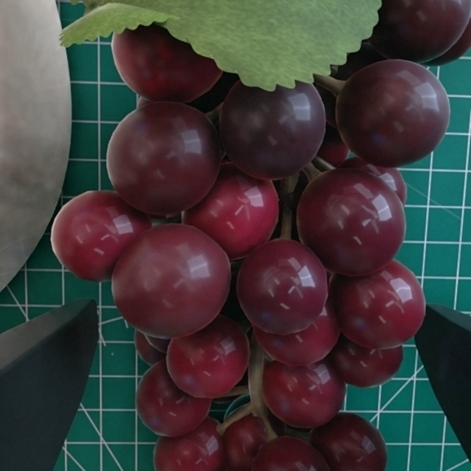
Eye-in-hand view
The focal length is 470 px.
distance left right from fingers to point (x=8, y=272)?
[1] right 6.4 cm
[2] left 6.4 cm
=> [2] left 6.4 cm
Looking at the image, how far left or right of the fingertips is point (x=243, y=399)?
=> left 0.3 cm
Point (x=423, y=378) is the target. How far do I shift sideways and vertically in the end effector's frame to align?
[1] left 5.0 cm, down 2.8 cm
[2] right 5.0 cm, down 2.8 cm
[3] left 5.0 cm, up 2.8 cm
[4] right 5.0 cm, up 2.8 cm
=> [2] right 5.0 cm, down 2.8 cm
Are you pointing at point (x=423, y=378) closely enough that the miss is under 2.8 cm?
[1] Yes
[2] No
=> [2] No
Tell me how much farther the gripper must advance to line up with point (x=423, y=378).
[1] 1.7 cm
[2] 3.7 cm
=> [1] 1.7 cm
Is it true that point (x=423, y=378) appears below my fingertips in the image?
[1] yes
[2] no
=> [1] yes
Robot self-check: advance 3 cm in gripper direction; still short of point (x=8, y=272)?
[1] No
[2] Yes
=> [1] No
